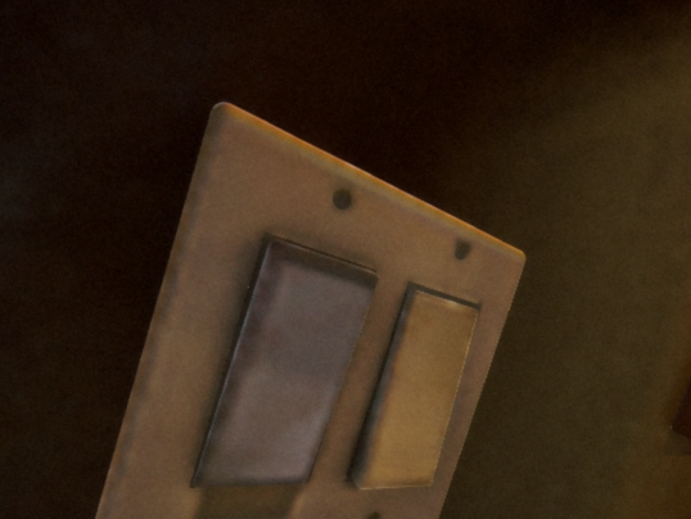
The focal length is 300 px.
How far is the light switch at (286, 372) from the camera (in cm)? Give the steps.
Actual size ≈ 6.2 cm
Opposite edges: (249, 485), (325, 255)
Size in the image = sqrt((325 - 249)^2 + (485 - 255)^2) = 242 px
Distance = focal length * actual size / size in the image = 300 * 6.2 / 242 = 7.7 cm
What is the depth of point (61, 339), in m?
0.065
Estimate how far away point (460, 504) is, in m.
0.135
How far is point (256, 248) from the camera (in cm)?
7.0
